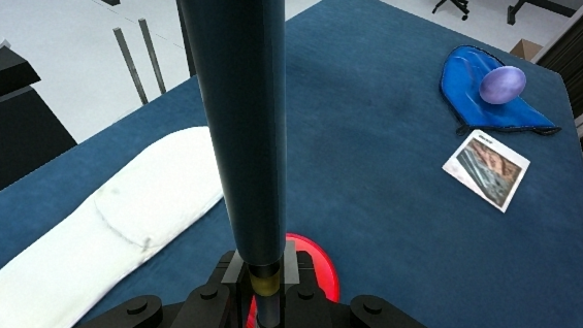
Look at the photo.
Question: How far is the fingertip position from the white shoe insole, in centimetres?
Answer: about 19.6 centimeters

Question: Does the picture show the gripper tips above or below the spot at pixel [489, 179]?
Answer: below

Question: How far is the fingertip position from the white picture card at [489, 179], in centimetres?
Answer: about 37.6 centimeters

